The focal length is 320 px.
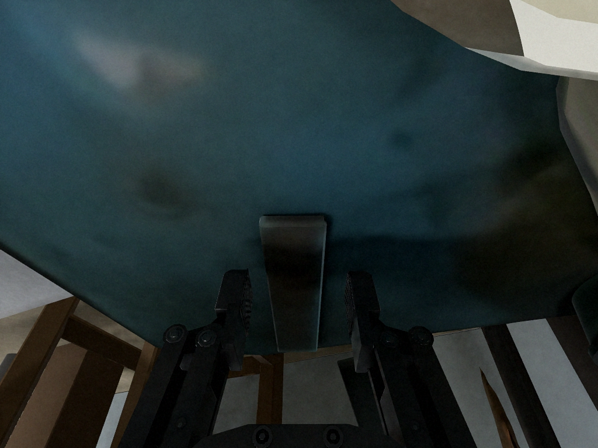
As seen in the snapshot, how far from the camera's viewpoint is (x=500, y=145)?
0.105 meters

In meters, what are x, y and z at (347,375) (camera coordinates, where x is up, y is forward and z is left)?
(-0.109, 0.233, -0.035)

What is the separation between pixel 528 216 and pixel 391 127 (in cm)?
7.4

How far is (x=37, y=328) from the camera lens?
542 mm

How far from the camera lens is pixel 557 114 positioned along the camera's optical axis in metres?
0.097

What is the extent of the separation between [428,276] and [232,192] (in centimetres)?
10.4

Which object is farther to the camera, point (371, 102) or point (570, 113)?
point (371, 102)

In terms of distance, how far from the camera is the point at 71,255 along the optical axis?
5.79 inches

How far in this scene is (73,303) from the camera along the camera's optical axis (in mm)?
590

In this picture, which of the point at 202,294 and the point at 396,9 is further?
the point at 202,294

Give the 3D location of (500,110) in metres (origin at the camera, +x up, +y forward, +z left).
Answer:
(0.034, 0.096, -0.060)

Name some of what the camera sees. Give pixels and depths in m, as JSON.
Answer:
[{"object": "dark flat bar", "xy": [292, 270], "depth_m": 0.145}]

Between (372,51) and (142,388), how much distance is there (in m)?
0.432

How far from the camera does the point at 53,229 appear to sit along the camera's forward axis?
134 mm

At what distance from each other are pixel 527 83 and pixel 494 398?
1.746ft

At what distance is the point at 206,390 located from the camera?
88mm

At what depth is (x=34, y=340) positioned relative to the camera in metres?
0.530

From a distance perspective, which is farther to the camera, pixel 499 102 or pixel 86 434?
pixel 86 434
